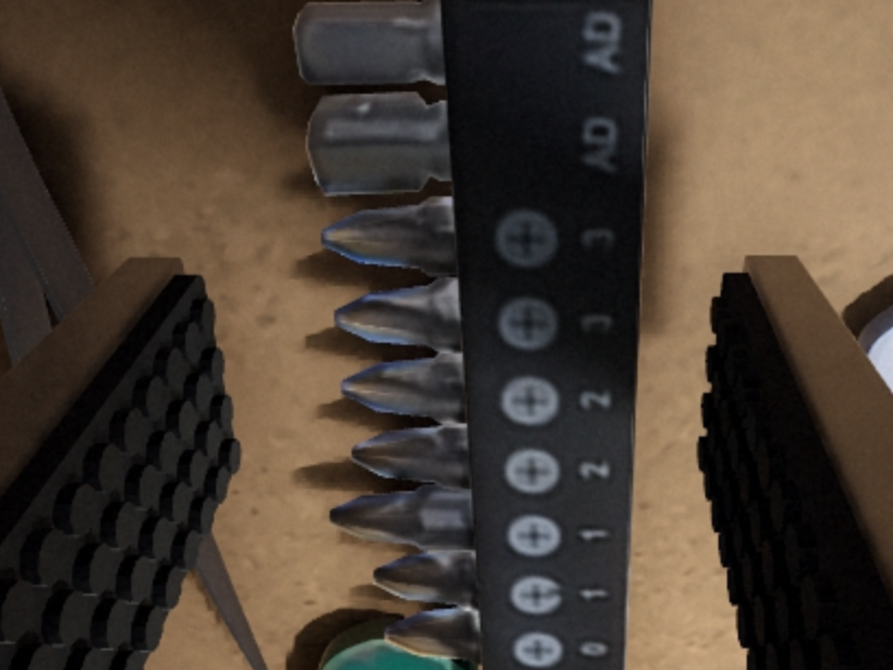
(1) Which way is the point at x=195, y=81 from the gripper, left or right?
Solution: Left for the point at x=195, y=81.
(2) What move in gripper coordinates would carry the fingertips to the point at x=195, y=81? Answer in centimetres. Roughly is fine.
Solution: Move the gripper 3 centimetres left, 2 centimetres up and 1 centimetre forward.
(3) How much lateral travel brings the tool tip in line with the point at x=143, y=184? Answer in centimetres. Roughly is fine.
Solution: 3 centimetres left or so.
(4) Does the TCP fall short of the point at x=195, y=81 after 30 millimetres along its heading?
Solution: No.
